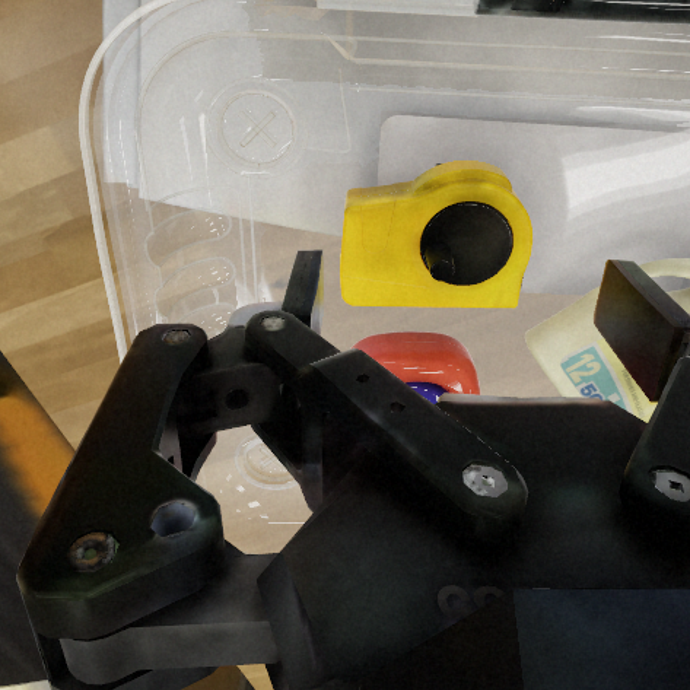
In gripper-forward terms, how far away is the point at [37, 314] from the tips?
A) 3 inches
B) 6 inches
B
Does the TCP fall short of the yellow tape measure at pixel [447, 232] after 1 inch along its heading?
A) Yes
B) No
B
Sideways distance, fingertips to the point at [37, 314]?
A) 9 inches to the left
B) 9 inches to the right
A
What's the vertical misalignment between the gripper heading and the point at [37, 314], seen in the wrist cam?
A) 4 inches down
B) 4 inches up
A
